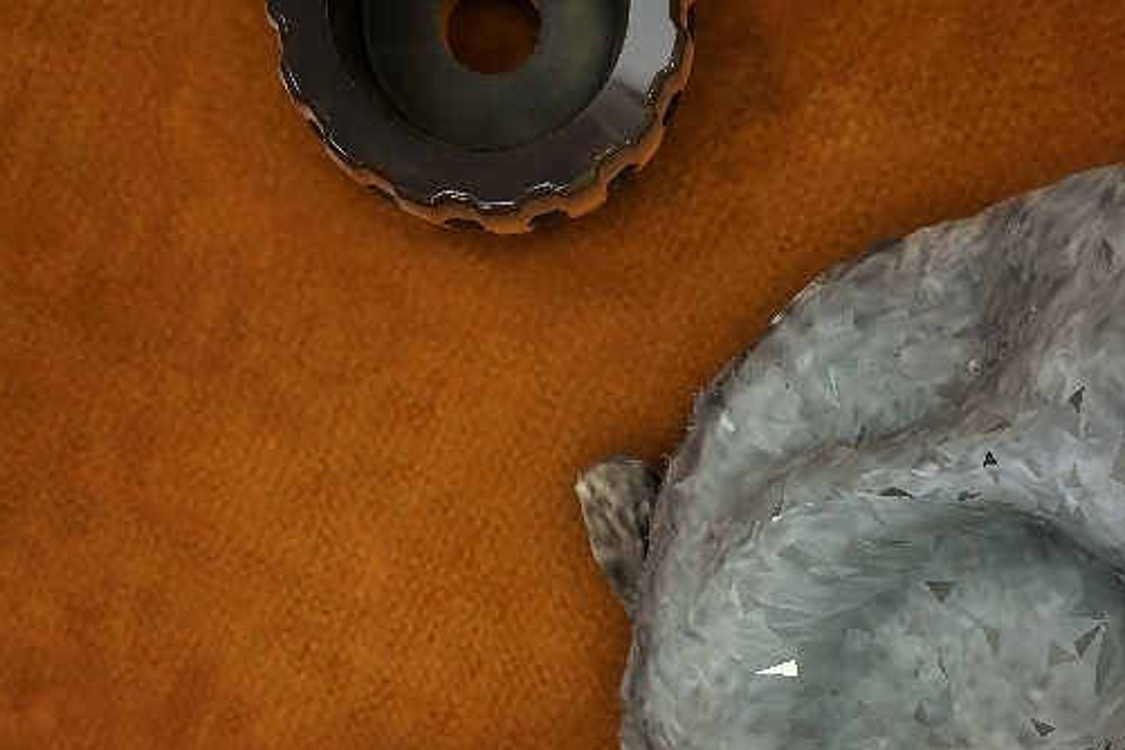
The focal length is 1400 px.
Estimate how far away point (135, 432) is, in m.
0.232
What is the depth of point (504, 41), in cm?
22.3
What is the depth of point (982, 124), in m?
0.226
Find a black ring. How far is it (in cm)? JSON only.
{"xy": [546, 126], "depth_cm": 21.2}
